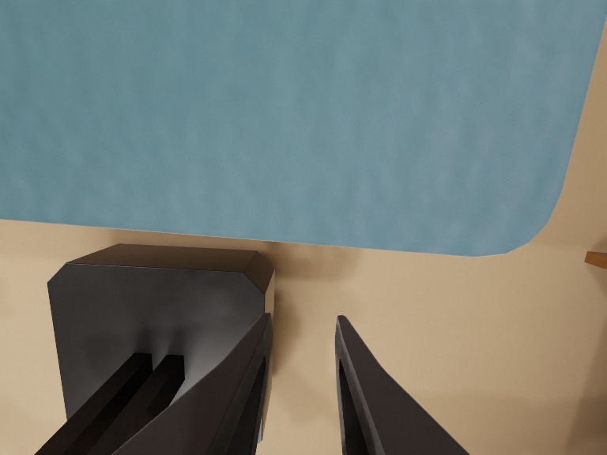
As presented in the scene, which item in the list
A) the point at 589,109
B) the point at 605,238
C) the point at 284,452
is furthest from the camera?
the point at 284,452

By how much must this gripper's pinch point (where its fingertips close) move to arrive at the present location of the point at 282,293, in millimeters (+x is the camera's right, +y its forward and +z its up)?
(-77, 896, -203)

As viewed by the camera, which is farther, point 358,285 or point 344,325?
point 358,285

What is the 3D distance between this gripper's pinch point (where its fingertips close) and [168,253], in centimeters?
87.1

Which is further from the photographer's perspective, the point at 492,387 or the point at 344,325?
the point at 492,387

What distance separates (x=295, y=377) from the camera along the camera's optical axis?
3.508ft

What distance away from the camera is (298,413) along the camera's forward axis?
1.10 metres

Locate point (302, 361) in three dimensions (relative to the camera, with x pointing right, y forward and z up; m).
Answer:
(-0.005, 1.055, -0.516)

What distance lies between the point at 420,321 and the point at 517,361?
408mm

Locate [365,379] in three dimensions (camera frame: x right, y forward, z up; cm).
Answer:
(1.5, 6.5, -3.6)

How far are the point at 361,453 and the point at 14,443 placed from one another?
6.113 ft

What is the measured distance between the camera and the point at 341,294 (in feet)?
3.27

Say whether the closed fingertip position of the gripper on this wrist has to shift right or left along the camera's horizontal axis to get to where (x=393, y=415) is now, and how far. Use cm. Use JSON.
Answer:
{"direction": "right", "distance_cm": 1.8}

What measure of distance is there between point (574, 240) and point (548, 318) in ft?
0.97

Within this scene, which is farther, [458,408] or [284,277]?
[458,408]

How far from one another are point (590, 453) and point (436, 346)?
2.653ft

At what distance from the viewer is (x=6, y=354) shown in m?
1.08

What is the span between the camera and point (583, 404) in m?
1.06

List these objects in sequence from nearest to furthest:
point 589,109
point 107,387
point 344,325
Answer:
1. point 344,325
2. point 107,387
3. point 589,109

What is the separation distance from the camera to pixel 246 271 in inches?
29.89

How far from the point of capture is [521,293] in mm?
979

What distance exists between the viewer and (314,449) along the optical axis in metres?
1.13

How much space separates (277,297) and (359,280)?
30.3cm

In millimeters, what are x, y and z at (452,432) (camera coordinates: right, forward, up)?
(598, 1100, -824)

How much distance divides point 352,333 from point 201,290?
0.73 meters

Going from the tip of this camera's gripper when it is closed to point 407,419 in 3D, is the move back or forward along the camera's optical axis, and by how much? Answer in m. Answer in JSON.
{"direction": "back", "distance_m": 0.053}

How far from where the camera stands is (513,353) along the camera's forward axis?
102.6 centimetres
